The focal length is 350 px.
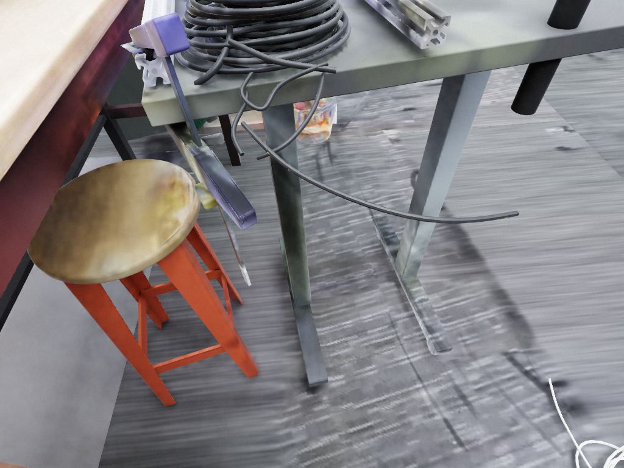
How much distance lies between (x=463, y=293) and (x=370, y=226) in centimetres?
46.3

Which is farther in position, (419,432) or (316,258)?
(316,258)

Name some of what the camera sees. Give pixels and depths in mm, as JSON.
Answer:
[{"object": "cable", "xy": [444, 220], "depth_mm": 215}, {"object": "stool", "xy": [103, 247], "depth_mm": 633}]

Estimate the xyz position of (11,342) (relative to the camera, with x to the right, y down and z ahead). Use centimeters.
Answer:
(-108.1, 39.1, 125.6)

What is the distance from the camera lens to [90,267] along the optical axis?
0.60 meters

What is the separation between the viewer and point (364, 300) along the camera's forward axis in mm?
1312

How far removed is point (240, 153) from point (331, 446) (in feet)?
3.26

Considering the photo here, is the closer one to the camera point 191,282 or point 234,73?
point 234,73

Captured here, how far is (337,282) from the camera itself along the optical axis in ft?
4.48

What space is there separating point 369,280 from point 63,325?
1160 millimetres

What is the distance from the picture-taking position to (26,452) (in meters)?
1.03

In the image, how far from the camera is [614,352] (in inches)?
45.25

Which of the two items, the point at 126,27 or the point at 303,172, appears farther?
the point at 303,172

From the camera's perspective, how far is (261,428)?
1.05 m

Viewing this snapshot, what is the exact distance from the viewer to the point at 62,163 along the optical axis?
0.43 m

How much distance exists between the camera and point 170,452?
3.334ft

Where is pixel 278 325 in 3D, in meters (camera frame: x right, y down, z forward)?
(-0.120, 0.331, 1.259)

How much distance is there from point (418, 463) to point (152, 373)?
774 millimetres
